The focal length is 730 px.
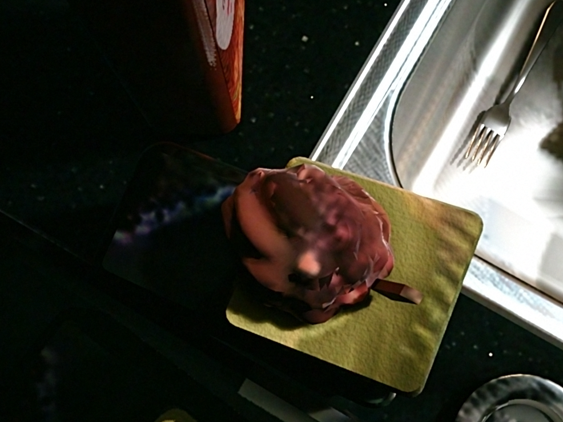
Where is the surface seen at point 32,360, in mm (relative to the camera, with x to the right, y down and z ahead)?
(-48, 29, 139)

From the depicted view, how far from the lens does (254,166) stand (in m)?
0.43

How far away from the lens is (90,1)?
0.26 m

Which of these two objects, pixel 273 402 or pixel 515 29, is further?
pixel 515 29

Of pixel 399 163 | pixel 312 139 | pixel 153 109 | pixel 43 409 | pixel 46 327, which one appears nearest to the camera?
pixel 43 409

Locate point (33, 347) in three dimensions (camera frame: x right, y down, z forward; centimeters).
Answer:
(-5.2, 2.8, 15.1)

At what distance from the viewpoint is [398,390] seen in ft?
0.90

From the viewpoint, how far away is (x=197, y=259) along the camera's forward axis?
0.30 metres

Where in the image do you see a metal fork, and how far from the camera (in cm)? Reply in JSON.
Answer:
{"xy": [554, 15], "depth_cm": 67.7}

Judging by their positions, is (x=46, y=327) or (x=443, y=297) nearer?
(x=46, y=327)

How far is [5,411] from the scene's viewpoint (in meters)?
0.10

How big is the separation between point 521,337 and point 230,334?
18.6 centimetres

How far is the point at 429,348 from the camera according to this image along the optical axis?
27.6cm

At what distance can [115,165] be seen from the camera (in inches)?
16.90

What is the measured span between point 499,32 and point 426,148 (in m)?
0.13

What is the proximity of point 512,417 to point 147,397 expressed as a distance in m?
0.28

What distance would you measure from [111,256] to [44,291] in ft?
0.21

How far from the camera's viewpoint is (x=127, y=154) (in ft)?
1.41
